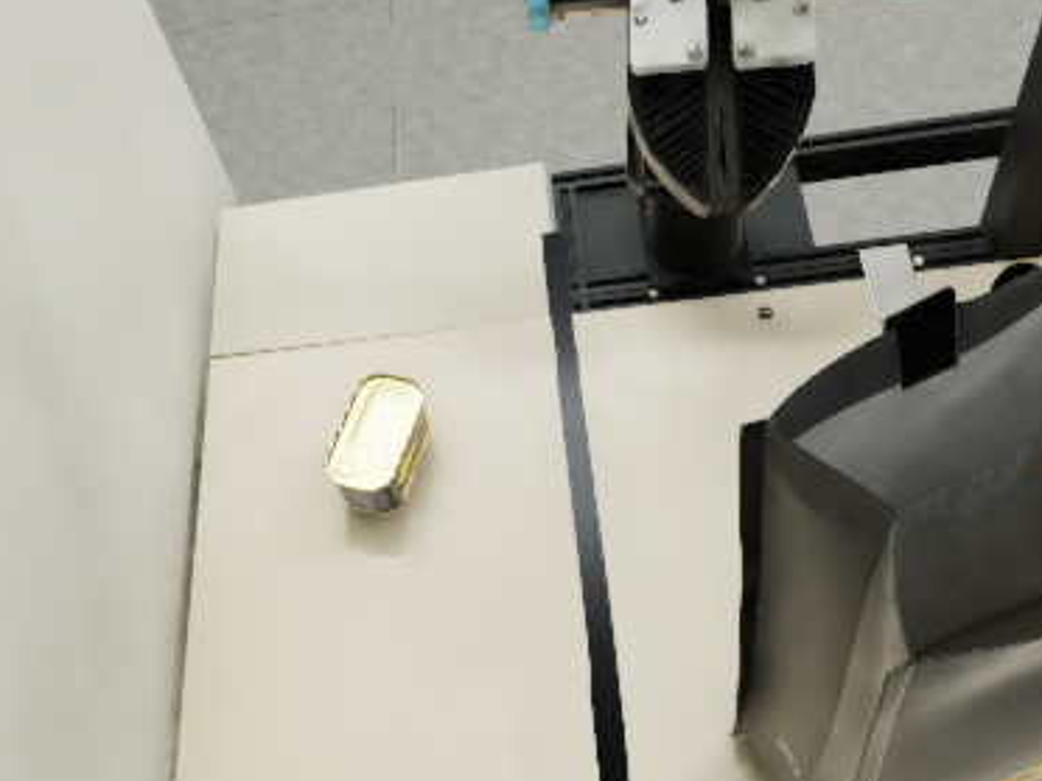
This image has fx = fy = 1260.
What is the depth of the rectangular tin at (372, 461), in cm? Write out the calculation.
True size ≈ 10.8 cm
Edge pixels: (355, 509), (404, 378)
Size in pixels = sqrt((404 - 355)^2 + (509 - 378)^2) = 140 px
Distance from the camera = focal length * true size / size in pixels = 1260 * 10.8 / 140 = 97.2 cm
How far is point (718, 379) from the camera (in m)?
0.973
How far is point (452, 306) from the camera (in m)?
1.065
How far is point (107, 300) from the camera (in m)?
0.899
